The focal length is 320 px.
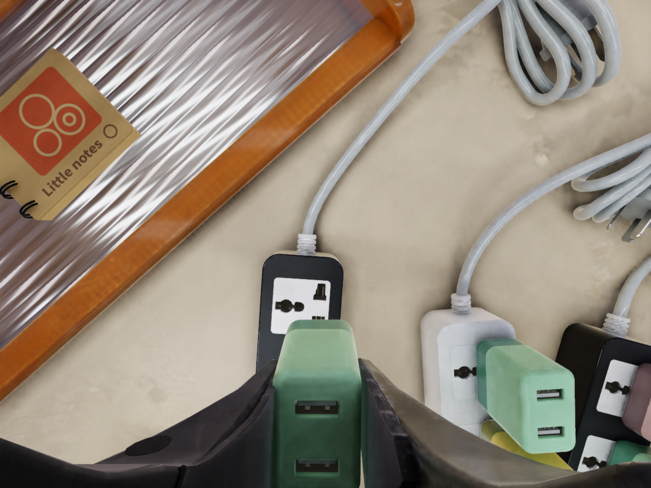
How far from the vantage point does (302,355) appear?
0.326ft

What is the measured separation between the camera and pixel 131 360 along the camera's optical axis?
0.220m

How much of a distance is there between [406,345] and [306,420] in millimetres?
150

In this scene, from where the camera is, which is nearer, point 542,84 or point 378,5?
point 378,5

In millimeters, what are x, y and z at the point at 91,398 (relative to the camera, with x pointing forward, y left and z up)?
(220, 161, -107)

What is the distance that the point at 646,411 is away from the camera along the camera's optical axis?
18.4 cm

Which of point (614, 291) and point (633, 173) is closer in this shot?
point (633, 173)

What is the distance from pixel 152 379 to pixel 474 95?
11.67 inches

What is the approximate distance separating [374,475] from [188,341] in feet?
0.580

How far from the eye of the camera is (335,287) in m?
0.191

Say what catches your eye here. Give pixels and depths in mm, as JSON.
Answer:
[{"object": "green plug", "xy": [319, 431], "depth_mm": 91}, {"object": "small notebook", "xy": [58, 104], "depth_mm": 180}]

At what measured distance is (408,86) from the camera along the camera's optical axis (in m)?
0.188

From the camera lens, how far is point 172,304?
219 mm

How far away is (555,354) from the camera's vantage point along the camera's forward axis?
0.228 m

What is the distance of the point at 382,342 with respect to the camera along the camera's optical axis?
22.4 cm

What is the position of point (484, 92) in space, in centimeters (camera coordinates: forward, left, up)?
(21.9, -11.0, 10.4)

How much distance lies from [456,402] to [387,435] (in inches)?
6.35
